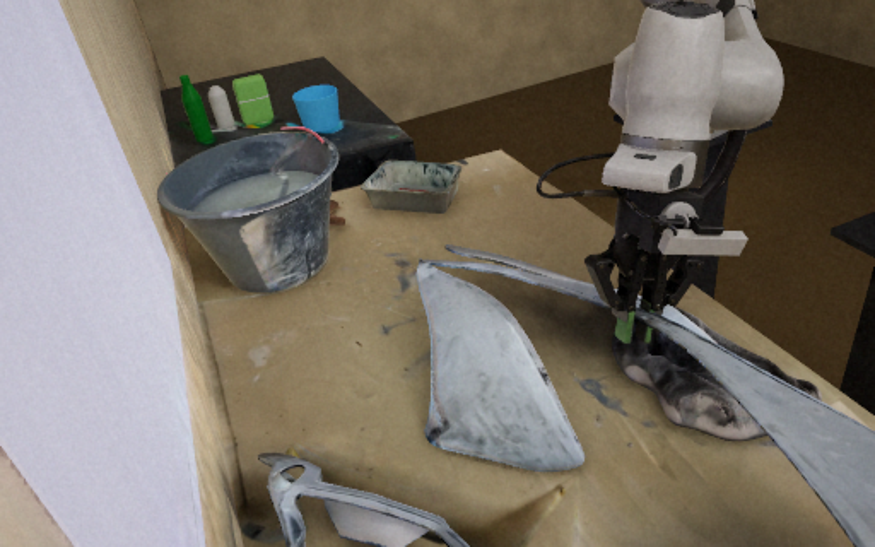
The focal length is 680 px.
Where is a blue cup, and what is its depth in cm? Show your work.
Pixel: (325, 113)
Edges: (297, 110), (338, 107)
Apparent size = √((338 − 297)² + (110 − 107)²) = 41 px
Real size ≈ 11.1 cm
Distance from the camera = focal length × real size / apparent size = 680 × 11.1 / 41 = 184.1 cm
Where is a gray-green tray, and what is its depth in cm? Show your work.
Pixel: (438, 188)
Edges: (362, 182), (457, 189)
Apparent size = √((457 − 362)² + (189 − 182)²) = 95 px
Real size ≈ 19.2 cm
Distance from the camera = focal length × real size / apparent size = 680 × 19.2 / 95 = 137.4 cm
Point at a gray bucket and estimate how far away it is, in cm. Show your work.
Pixel: (229, 190)
Edges: (208, 254), (331, 142)
Apparent size = √((331 − 208)² + (254 − 142)²) = 166 px
Real size ≈ 28.2 cm
Distance from the camera = focal length × real size / apparent size = 680 × 28.2 / 166 = 115.5 cm
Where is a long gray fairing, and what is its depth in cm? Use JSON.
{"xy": [768, 399], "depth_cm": 58.3}
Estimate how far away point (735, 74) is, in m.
0.718
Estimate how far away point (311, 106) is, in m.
1.828
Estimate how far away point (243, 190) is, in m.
1.220
